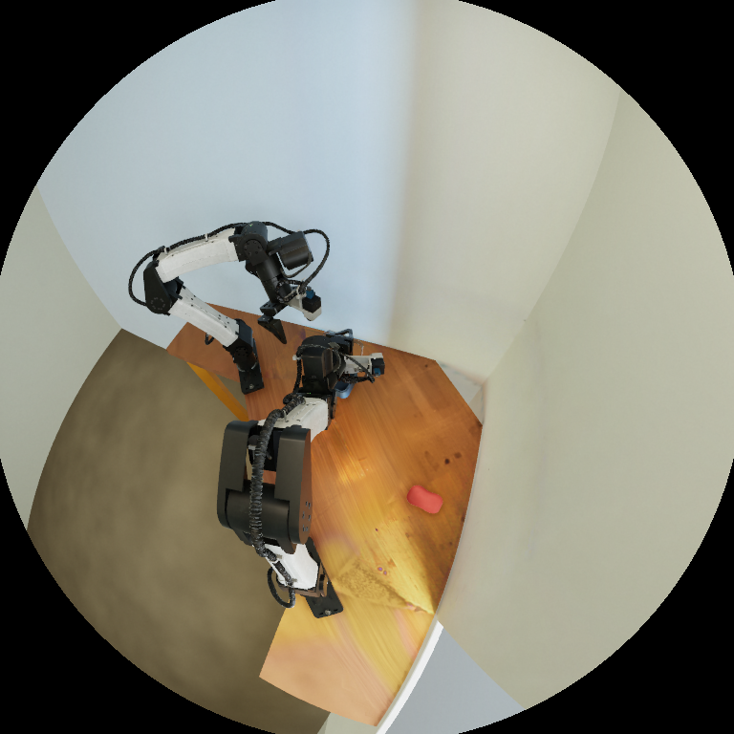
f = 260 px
- Is the red soap bar located at (420,494) or pixel (314,587) the nearer one?
(A) the red soap bar located at (420,494)
(B) pixel (314,587)
- B
- Is pixel (269,247) or pixel (273,417) the nearer one?
(A) pixel (273,417)
(B) pixel (269,247)
- A
- Is pixel (271,527) or pixel (313,304) the nearer one?
(A) pixel (313,304)
(B) pixel (271,527)
- B
- Tell me how far into the scene pixel (333,337) sits, measured from the camera.
(A) 0.581 m
(B) 0.282 m
(C) 0.405 m
(D) 0.834 m
- A
- Is distance camera to pixel (222,317) smaller than 0.3 m?
(A) No
(B) Yes
- A
- Now find how far the red soap bar located at (420,494) is from pixel (333,337).
(A) 0.417 m
(B) 0.232 m
- A
